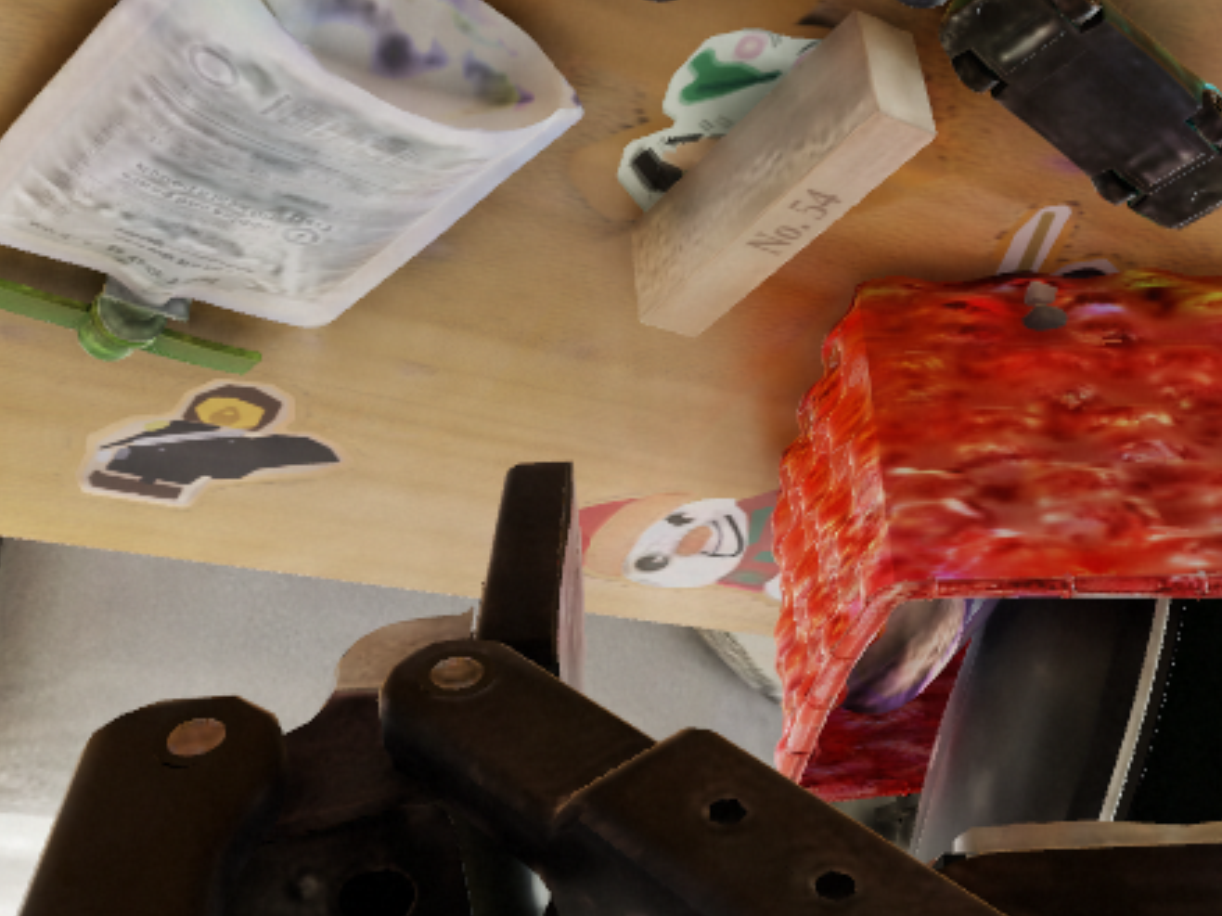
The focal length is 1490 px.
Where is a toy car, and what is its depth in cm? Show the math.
Position in the image: (1092, 70)
Endpoints: (1055, 150), (1152, 39)
Span in pixels = √((1152 - 1055)² + (150 - 39)²) = 147 px
Physical span ≈ 2.7 cm
Depth = focal length · physical span / span in pixels = 1490 · 2.7 / 147 = 27.4 cm
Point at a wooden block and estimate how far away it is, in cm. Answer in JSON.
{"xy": [842, 82], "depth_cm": 26.8}
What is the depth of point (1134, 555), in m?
0.30
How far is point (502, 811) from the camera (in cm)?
9.9
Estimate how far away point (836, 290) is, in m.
0.35
